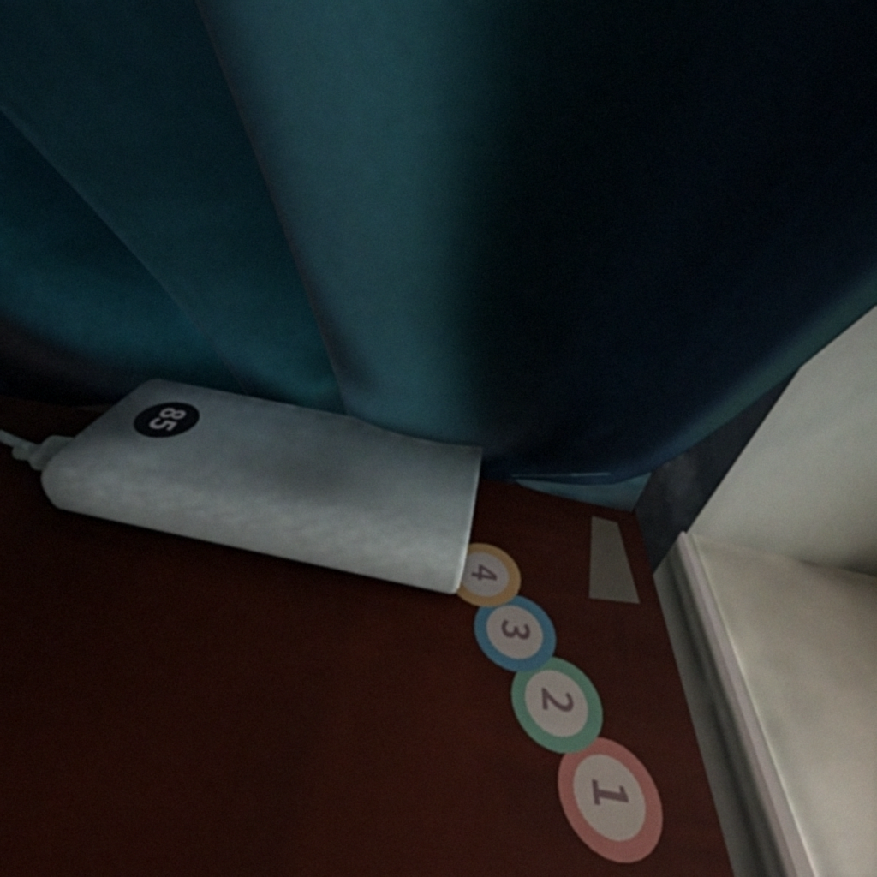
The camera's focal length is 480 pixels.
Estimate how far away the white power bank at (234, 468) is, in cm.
17.7
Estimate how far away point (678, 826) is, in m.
0.127
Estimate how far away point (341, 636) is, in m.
0.156
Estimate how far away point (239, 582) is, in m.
0.167
